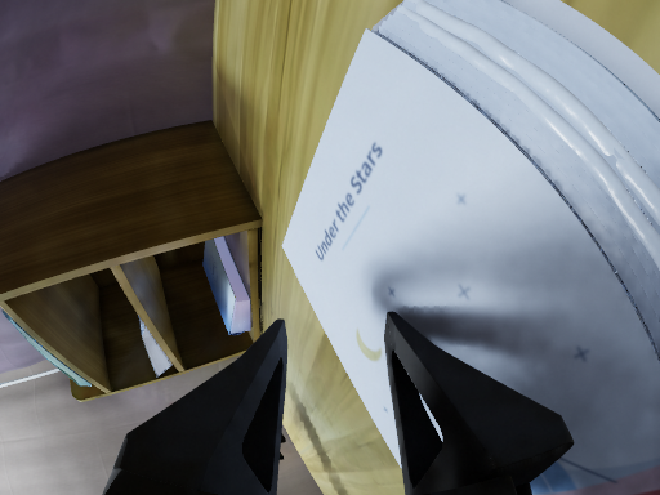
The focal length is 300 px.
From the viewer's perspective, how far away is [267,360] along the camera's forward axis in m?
0.081

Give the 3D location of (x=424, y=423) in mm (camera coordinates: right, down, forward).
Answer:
(31, 57, 84)

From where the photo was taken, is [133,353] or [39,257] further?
[133,353]

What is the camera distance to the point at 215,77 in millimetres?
372

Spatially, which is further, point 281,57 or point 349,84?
point 281,57

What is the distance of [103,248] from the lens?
24.7cm

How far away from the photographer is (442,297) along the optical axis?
0.293ft

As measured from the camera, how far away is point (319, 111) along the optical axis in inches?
6.46

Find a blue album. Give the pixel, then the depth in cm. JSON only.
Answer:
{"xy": [236, 298], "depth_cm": 40.4}

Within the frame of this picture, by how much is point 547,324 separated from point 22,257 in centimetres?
42.0

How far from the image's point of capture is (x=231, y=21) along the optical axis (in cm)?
26.2

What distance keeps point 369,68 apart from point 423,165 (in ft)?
0.134

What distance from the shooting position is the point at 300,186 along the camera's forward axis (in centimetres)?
21.2

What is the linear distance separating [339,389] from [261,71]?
0.955 feet

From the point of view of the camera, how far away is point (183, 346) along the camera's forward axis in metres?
0.504

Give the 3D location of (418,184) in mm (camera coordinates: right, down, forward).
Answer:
(27, -19, 88)

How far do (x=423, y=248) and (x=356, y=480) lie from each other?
1.206 ft

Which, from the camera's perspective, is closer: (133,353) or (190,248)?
(133,353)
